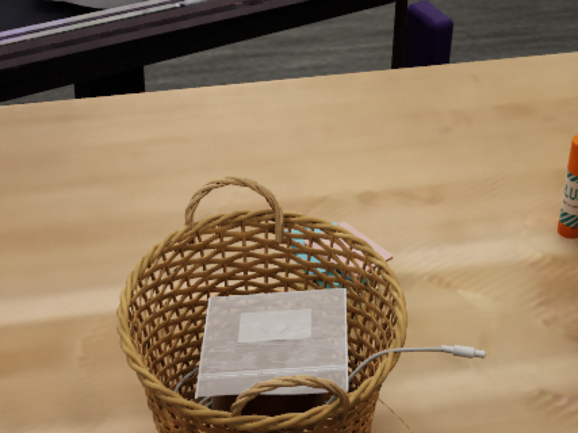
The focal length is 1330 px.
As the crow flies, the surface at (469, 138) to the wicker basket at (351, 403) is 0.460 m.
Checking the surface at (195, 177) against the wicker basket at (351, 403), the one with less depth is the wicker basket at (351, 403).
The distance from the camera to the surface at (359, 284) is 0.795 m.
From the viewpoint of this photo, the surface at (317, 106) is 1.142 m away.
